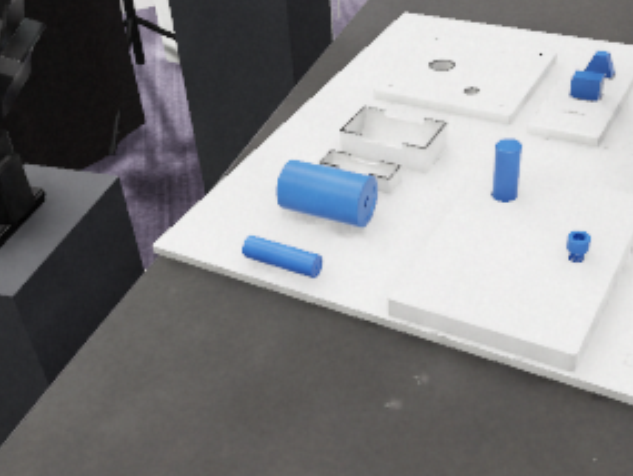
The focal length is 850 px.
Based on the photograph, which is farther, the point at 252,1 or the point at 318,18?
the point at 318,18

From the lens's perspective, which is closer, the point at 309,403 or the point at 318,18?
the point at 309,403

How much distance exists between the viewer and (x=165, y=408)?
0.44 metres

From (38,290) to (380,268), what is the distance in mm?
226

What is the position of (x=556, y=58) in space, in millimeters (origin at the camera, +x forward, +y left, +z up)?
(700, -194, 143)

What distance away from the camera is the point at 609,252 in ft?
1.59

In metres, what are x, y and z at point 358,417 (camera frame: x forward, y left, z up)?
(0.426, -0.022, -0.091)

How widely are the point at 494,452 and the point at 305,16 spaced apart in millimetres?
674

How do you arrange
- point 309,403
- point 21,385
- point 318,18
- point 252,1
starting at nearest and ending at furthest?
point 309,403 < point 21,385 < point 252,1 < point 318,18

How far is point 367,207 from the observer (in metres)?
0.54

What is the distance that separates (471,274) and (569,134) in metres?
0.18

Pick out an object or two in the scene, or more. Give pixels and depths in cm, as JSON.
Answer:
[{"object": "thin blue cylinder", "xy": [309, 268], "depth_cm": 49.8}, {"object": "thick blue cylinder", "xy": [343, 185], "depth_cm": 52.8}]

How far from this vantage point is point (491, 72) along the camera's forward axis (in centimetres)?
67.9

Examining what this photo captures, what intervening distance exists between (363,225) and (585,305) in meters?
0.15

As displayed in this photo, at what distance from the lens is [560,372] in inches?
17.01

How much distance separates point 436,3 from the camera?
0.83m

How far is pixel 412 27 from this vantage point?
0.78 m

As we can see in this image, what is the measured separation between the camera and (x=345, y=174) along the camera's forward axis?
21.02 inches
